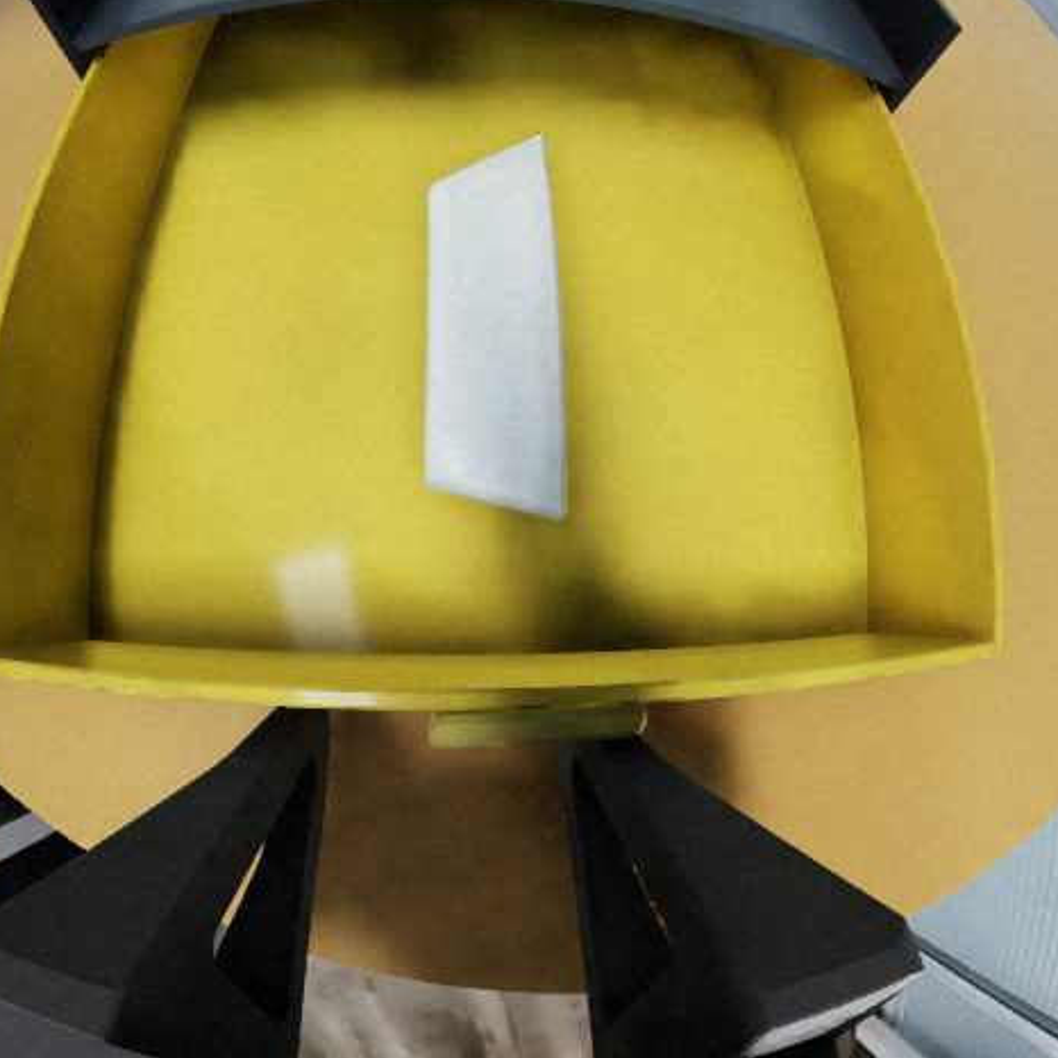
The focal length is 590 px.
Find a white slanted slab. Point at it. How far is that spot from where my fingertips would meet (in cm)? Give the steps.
Where the fingertips would meet: pixel (443, 703), depth ≈ 10.9 cm
White slanted slab: pixel (514, 318), depth ≈ 12.1 cm
Forward = object depth − fingertip depth = 12.1 − 10.9 = 1.2 cm
Right of the fingertips ≈ 1.5 cm
Down from the fingertips ≈ -7.9 cm
Distance = √(forward² + right² + down²) = √(1.2² + 1.5² + (-7.9)²) = 8.1 cm
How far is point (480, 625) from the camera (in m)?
0.120
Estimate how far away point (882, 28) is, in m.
0.081
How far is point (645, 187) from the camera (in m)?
0.132
